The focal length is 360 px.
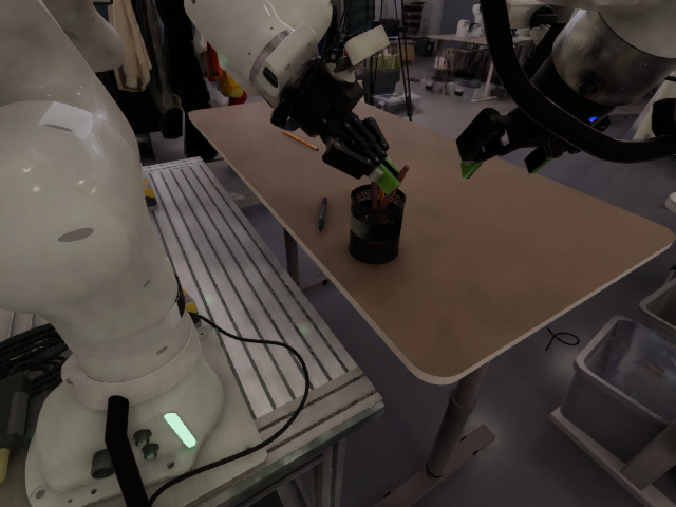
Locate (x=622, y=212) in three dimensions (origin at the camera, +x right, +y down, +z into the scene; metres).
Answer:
(0.555, -0.079, 0.699)

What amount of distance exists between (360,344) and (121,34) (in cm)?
189.1

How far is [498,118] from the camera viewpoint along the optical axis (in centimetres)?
36.2

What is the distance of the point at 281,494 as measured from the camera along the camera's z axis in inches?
37.68

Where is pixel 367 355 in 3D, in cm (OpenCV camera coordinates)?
(12.1, 42.6, 149.9)

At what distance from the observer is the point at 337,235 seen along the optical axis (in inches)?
24.61

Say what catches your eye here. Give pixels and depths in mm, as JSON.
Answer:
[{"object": "black mesh pen holder", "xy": [363, 209], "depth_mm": 510}]

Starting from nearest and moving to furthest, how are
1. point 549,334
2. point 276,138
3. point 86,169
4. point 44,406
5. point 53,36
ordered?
point 86,169, point 53,36, point 44,406, point 276,138, point 549,334

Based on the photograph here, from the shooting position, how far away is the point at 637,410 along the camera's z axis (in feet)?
3.33

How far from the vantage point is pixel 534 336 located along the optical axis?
1592 millimetres

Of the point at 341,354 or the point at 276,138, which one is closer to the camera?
the point at 341,354

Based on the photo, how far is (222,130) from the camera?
105.9 centimetres

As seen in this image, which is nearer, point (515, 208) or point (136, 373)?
point (136, 373)

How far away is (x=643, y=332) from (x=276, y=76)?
1.49m

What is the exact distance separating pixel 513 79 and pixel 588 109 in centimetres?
8.9

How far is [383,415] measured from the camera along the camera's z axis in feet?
4.24

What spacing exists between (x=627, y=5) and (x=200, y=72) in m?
2.19

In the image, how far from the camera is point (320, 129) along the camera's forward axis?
45.1cm
